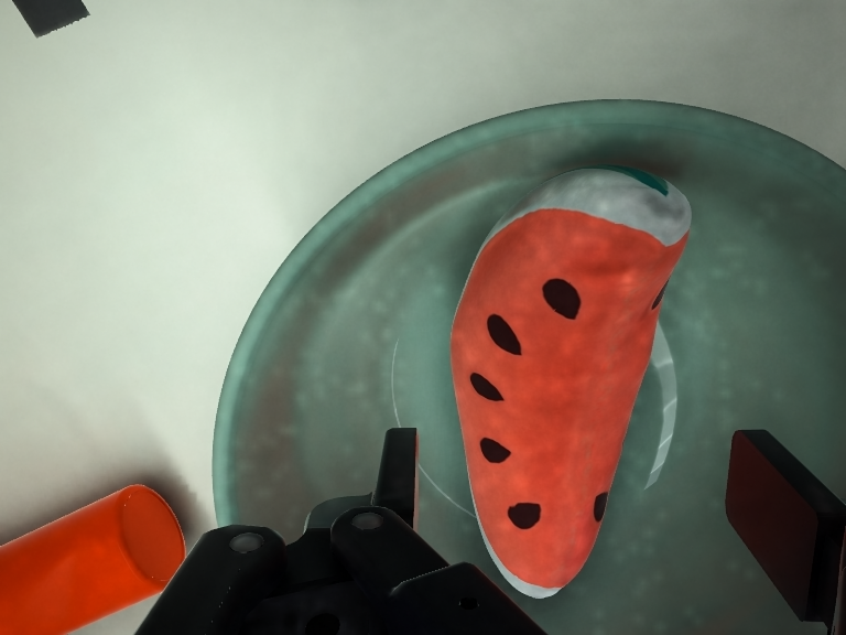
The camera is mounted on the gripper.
**Question:** Verify: width of the watermelon slice toy > 9 centimeters?
**Answer:** No.

